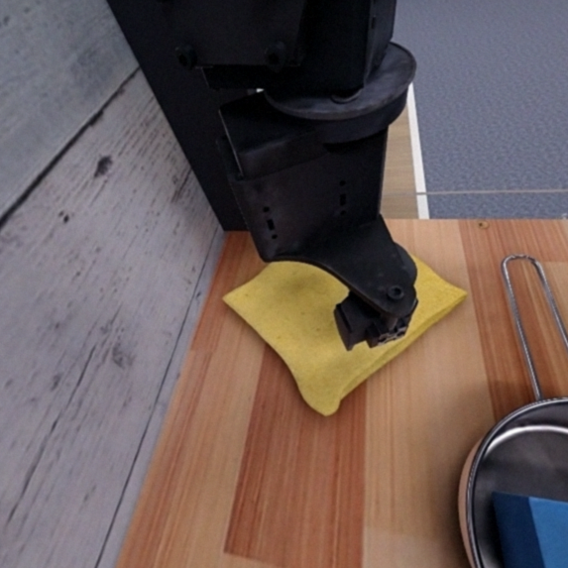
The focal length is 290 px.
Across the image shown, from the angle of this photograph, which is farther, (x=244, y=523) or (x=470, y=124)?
(x=470, y=124)

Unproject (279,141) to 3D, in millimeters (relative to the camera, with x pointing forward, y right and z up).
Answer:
(71, -1, 35)

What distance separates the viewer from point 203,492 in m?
0.143

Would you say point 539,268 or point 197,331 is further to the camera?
point 197,331

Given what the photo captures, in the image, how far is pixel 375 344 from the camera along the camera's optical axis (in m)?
0.108

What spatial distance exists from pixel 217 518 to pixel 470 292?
7.20 inches

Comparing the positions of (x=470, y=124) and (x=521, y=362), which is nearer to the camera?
(x=521, y=362)

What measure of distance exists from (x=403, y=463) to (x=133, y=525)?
13.4cm

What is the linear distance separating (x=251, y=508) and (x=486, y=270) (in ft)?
0.616

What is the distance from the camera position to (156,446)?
15.8cm

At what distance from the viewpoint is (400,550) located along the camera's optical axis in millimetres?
119

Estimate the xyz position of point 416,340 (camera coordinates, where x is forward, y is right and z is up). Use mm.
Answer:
(163, 76, -32)

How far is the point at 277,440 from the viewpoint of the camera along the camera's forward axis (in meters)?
0.149

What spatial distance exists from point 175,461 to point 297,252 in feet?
0.432

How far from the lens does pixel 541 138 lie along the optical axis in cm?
106.4

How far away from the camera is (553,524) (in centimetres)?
9.2

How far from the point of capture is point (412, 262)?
10.4 cm
